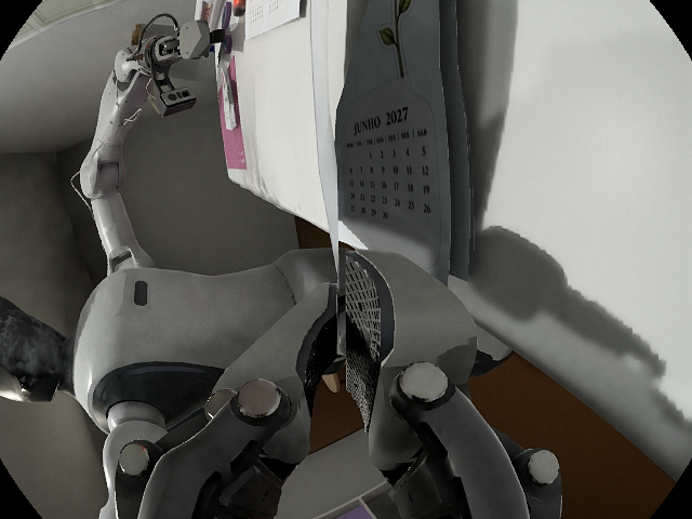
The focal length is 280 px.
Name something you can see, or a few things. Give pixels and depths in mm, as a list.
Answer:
- purple scissors (225, 22): 352 mm
- pink cutting mat (237, 112): 428 mm

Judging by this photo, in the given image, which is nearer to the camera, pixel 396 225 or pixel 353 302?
pixel 353 302

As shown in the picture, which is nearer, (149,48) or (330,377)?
(149,48)

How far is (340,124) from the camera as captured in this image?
138 mm

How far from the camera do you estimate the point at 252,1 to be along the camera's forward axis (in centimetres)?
22.0

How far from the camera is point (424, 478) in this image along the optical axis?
0.108 feet

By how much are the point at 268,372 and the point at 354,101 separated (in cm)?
12.4

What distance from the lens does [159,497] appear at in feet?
0.06

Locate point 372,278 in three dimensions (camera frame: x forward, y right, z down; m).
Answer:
(0.054, 0.005, 0.004)

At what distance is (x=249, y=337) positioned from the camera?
42.7cm

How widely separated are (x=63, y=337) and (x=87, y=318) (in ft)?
0.48

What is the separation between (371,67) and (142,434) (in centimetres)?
43.4

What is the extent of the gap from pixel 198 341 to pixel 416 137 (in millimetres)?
408

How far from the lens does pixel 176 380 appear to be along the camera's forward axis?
0.33 metres

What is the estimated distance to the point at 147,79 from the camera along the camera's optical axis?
355 mm

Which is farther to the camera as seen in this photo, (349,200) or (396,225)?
(349,200)

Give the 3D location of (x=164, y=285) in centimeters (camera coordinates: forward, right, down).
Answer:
(40.6, -31.5, 4.6)

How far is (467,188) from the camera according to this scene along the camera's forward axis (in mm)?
84
